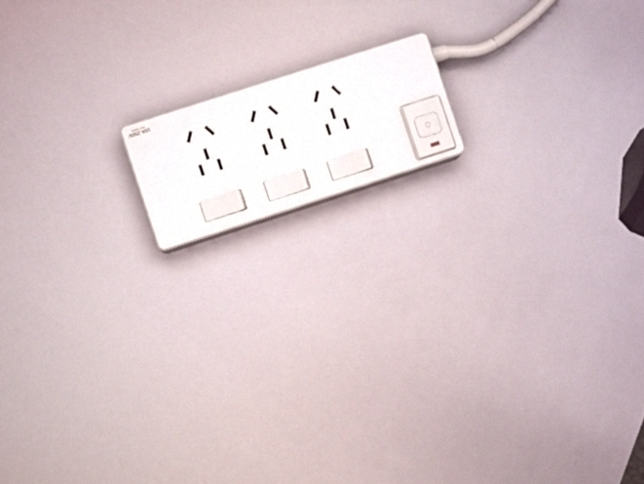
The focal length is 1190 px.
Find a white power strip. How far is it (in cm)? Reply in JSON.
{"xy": [309, 165], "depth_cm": 79.3}
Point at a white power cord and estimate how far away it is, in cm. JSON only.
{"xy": [486, 48], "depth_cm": 81.5}
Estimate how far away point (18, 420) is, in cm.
79.6
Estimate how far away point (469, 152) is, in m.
0.83
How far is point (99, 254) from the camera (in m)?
0.81
